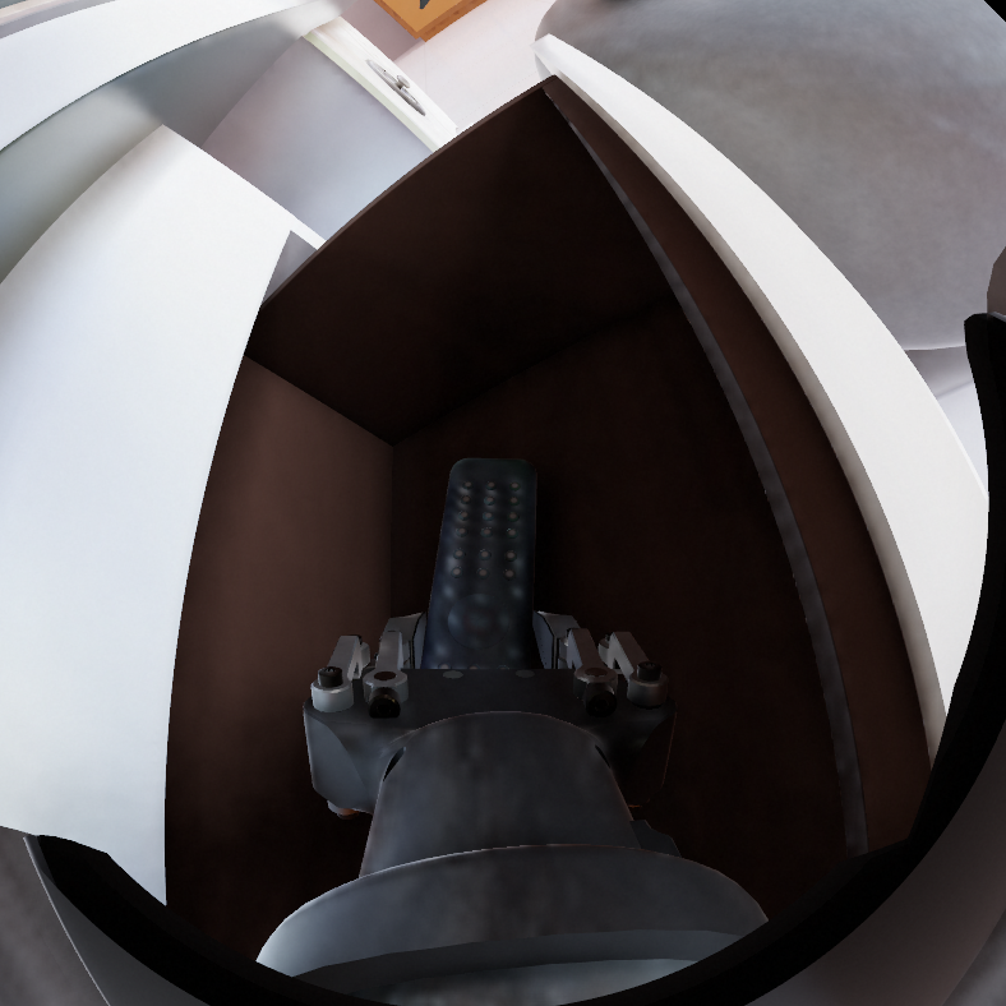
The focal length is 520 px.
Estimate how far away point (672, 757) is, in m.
0.200
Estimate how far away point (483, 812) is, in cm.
6.3
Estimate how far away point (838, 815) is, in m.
0.147
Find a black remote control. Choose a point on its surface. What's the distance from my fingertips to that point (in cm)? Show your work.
Where the fingertips would meet: at (479, 616), depth ≈ 23.5 cm
Black remote control: at (474, 562), depth ≈ 23.9 cm
Forward = object depth - fingertip depth = 23.9 - 23.5 = 0.4 cm
Right of the fingertips ≈ -0.2 cm
Down from the fingertips ≈ -2.5 cm
Distance = √(forward² + right² + down²) = √(0.4² + (-0.2)² + (-2.5)²) = 2.5 cm
